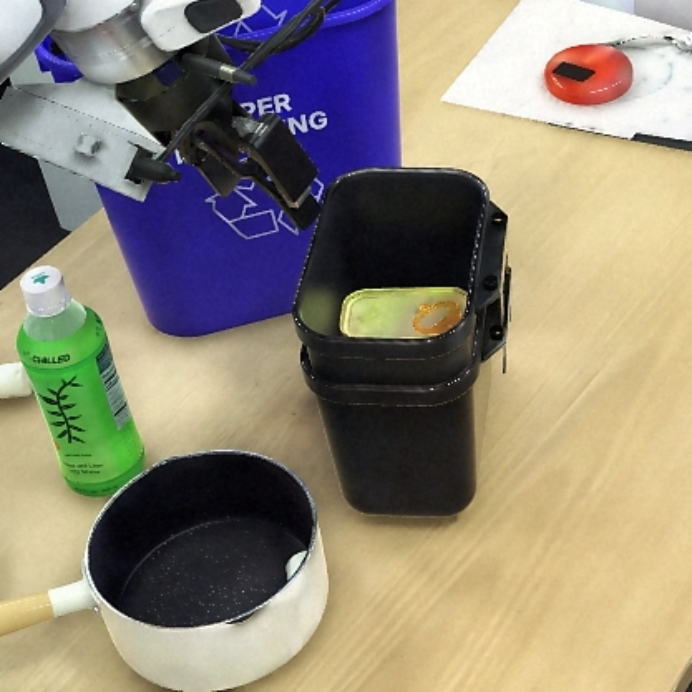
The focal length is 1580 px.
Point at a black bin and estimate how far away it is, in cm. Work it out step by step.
Location: (467, 238)
Edge pixels: (300, 273), (504, 278)
Size in pixels = sqrt((504 - 300)^2 + (278 - 273)^2) = 204 px
True size ≈ 14.5 cm
Distance from the camera = focal length * true size / size in pixels = 1580 * 14.5 / 204 = 112.3 cm
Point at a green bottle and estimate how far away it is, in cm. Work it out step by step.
Location: (90, 427)
Edge pixels: (41, 409), (121, 383)
Size in pixels = sqrt((121 - 41)^2 + (409 - 383)^2) = 84 px
True size ≈ 6.1 cm
Distance from the camera = focal length * true size / size in pixels = 1580 * 6.1 / 84 = 114.7 cm
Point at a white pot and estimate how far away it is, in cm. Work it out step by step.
Location: (194, 599)
Edge pixels: (140, 675), (210, 451)
Size in pixels = sqrt((210 - 140)^2 + (675 - 451)^2) = 235 px
True size ≈ 17.1 cm
Distance from the camera = focal length * true size / size in pixels = 1580 * 17.1 / 235 = 115.0 cm
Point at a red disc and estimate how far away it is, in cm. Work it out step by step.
Location: (598, 72)
Edge pixels: (544, 75), (633, 75)
Size in pixels = 633 - 544 = 89 px
True size ≈ 9.2 cm
Distance from the camera = focal length * true size / size in pixels = 1580 * 9.2 / 89 = 163.3 cm
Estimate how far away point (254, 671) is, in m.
1.104
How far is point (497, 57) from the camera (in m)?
1.685
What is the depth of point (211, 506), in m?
1.214
